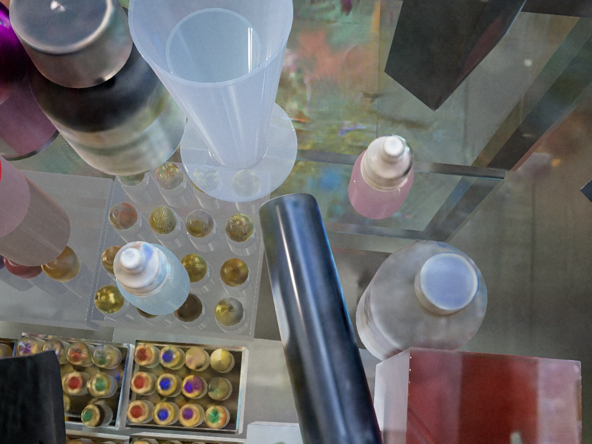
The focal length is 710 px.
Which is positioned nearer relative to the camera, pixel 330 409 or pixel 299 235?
pixel 330 409

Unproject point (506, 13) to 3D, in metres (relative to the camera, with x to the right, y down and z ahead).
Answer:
(0.091, -0.091, 0.309)

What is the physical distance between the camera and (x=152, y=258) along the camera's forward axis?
276 millimetres

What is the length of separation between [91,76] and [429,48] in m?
0.142

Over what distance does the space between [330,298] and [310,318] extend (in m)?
0.013

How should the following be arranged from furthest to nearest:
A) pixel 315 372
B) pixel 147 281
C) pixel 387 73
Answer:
pixel 387 73 > pixel 315 372 > pixel 147 281

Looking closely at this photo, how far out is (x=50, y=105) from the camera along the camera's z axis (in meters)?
0.278

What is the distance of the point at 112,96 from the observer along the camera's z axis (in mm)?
274

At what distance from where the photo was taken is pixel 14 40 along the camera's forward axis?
0.283 meters

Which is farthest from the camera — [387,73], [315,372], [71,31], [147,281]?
[387,73]

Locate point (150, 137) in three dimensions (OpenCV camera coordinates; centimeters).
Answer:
(-6.3, -3.6, 30.8)

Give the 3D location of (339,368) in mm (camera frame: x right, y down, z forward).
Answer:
(18, 61, 297)

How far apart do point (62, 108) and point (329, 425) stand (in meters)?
0.165

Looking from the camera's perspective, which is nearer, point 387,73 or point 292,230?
point 292,230

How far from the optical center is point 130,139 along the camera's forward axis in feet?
0.980

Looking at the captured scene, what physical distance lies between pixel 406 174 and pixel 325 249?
0.171ft

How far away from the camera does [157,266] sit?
276mm

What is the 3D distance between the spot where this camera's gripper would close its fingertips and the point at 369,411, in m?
0.222

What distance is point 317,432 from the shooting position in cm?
29.1

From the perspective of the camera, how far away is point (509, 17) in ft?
1.072

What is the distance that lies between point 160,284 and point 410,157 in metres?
0.113

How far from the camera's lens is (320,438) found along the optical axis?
29.0 centimetres

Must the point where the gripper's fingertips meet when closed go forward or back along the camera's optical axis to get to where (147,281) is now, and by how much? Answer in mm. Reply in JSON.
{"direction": "forward", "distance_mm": 192}

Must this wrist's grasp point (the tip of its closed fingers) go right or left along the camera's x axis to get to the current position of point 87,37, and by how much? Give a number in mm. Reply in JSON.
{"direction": "left", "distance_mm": 84}

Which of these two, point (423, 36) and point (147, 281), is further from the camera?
point (423, 36)

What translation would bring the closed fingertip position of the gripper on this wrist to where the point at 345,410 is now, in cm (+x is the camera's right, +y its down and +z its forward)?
(0.7, 5.6, 20.9)
